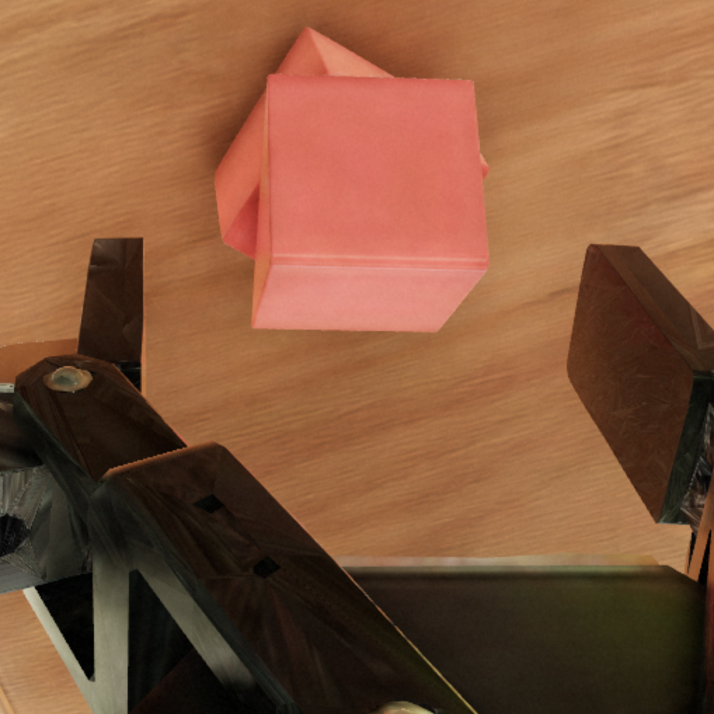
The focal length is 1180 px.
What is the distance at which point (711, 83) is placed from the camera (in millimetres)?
205

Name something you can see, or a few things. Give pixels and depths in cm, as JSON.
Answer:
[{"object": "red triangular block", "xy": [366, 149], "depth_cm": 16.0}]

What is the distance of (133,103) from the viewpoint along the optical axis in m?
0.19

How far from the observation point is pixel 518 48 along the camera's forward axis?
0.20 metres

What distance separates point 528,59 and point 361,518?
9.5cm

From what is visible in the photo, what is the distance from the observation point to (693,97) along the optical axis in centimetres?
20.6

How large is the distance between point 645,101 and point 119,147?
0.09 metres

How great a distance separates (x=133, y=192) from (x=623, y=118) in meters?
0.08

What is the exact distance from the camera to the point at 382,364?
0.22 meters

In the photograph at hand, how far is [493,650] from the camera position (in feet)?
0.31

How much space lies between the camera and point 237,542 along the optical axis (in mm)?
92

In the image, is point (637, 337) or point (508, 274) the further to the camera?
point (508, 274)

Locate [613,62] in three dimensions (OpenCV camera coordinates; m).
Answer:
(0.042, -0.049, 0.200)

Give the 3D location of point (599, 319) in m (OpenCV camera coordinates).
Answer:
(0.032, -0.005, 0.165)

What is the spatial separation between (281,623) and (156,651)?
0.079 feet

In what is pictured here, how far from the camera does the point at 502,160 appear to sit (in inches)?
8.11
